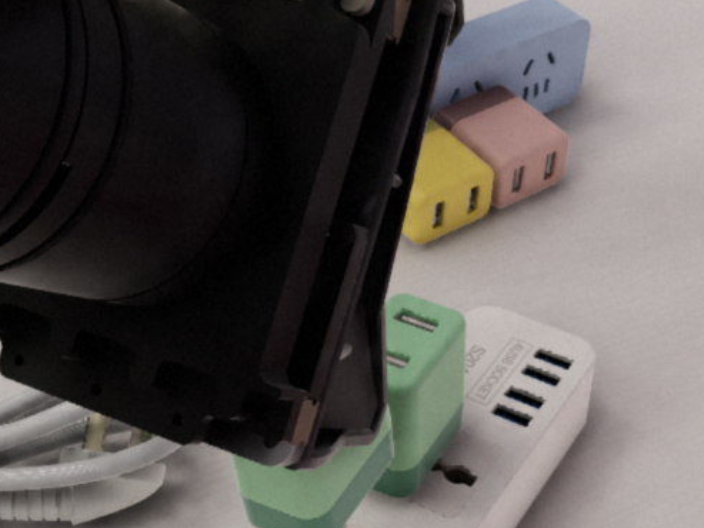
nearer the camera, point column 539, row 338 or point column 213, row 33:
Point column 213, row 33
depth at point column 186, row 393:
26.8 cm
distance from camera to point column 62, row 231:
22.0 cm
